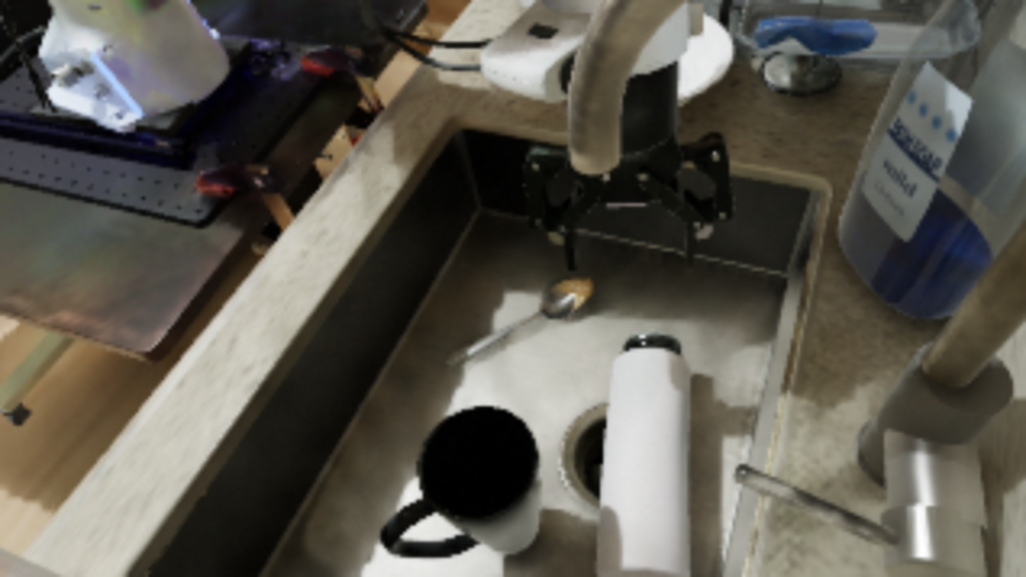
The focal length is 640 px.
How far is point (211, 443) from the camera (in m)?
0.50
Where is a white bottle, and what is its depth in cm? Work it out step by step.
Location: (646, 394)
Opposite edges: (603, 462), (686, 462)
Apparent span = 686 - 603 = 83 px
Actual span ≈ 7.0 cm
Distance from the camera = focal length · actual span / apparent span = 640 · 7.0 / 83 = 54.0 cm
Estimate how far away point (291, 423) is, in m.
0.57
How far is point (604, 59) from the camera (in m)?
0.26
